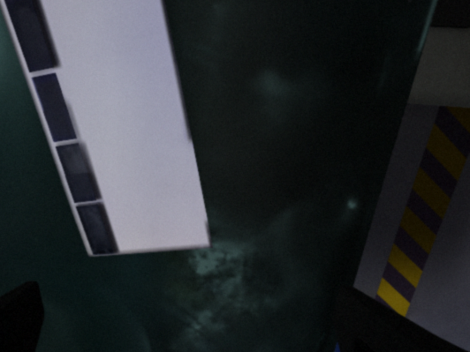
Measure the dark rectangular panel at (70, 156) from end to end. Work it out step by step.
Real size ≈ 2.0 cm
Edges: (66, 144), (76, 173)
Apparent size = √((76 − 66)² + (173 − 144)²) = 31 px
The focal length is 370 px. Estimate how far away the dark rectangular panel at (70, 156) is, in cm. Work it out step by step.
Distance = focal length × real size ÷ apparent size = 370 × 2.0 ÷ 31 = 23.9 cm
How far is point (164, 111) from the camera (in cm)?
22.0
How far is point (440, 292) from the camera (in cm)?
109.1
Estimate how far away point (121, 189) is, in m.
0.247
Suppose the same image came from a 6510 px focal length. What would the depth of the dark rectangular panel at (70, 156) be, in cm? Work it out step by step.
Distance = focal length × real size ÷ apparent size = 6510 × 2.0 ÷ 31 = 420.0 cm
